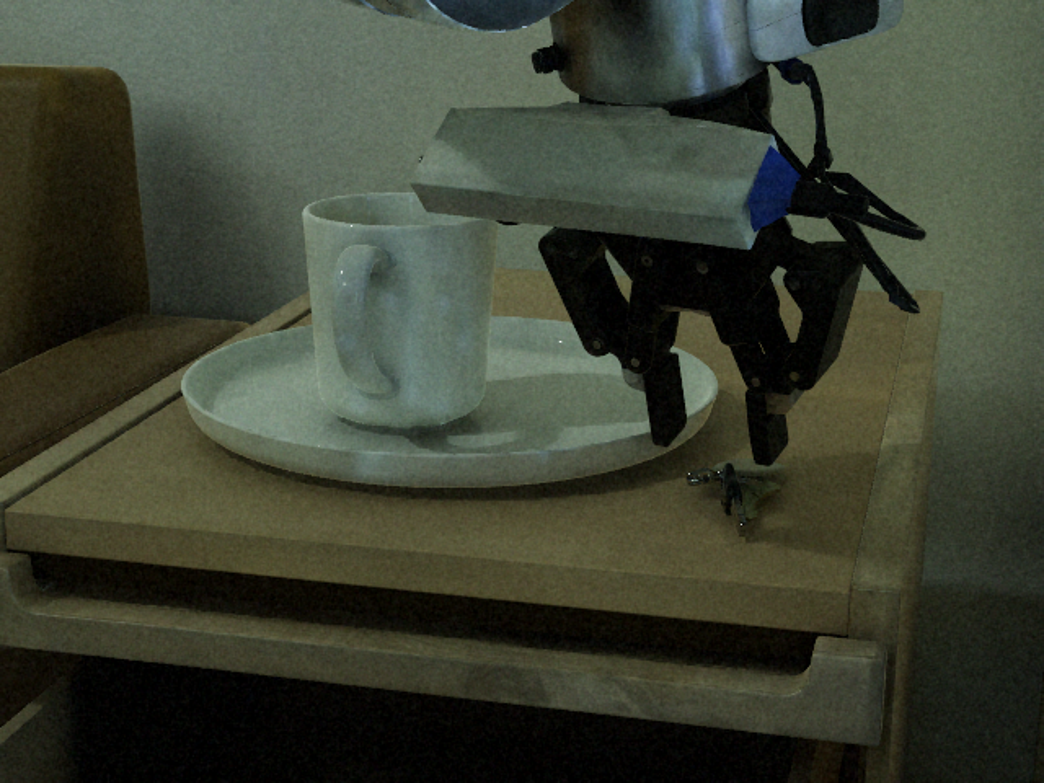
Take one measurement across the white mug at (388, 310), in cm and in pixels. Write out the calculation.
True span ≈ 8.5 cm
Endpoints: (311, 310), (492, 310)
Apparent span = 492 − 311 = 181 px
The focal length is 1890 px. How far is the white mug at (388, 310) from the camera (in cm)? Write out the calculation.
Distance = focal length × true span / apparent span = 1890 × 8.5 / 181 = 88.8 cm
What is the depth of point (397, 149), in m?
1.49
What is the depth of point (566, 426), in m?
0.90
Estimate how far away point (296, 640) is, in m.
0.76
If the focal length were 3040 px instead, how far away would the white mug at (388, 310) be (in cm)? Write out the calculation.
Distance = focal length × true span / apparent span = 3040 × 8.5 / 181 = 142.8 cm
